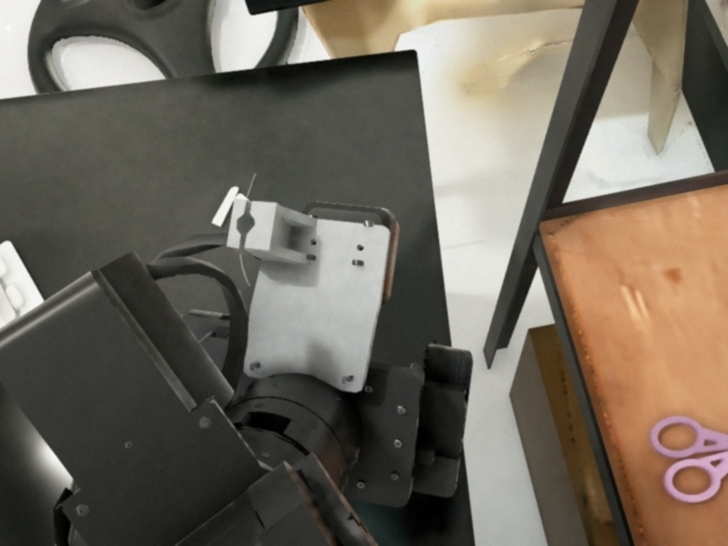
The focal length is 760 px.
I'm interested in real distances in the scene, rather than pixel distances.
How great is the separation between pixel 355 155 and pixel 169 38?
67.4cm

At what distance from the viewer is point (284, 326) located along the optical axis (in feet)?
1.029

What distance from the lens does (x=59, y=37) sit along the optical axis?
3.894ft

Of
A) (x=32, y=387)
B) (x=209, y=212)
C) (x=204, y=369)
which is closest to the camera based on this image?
(x=32, y=387)

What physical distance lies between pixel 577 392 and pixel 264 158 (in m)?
0.292

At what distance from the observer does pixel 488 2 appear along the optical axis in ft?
2.234

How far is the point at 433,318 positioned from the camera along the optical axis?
1.651 ft

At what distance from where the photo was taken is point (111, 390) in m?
0.209

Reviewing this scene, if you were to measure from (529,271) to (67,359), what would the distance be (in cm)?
57.6

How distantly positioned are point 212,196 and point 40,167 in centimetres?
14.2

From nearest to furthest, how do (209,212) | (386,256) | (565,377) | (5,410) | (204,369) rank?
(204,369) → (386,256) → (5,410) → (209,212) → (565,377)

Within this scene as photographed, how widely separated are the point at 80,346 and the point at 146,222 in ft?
1.187

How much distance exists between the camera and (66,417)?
8.15 inches

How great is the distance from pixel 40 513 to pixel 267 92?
339mm

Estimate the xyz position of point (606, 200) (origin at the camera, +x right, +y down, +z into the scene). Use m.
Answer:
(0.195, -0.059, 0.616)

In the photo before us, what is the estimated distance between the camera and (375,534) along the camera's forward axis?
17.75 inches

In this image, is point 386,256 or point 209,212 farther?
point 209,212

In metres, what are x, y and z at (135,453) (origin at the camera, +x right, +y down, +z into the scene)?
(-0.063, 0.050, 0.211)

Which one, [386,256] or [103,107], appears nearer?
[386,256]

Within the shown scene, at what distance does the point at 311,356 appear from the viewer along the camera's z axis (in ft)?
1.033

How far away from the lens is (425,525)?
1.478 ft

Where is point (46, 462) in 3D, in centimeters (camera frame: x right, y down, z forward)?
(-20.4, 12.2, 48.8)

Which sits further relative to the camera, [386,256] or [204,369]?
[386,256]
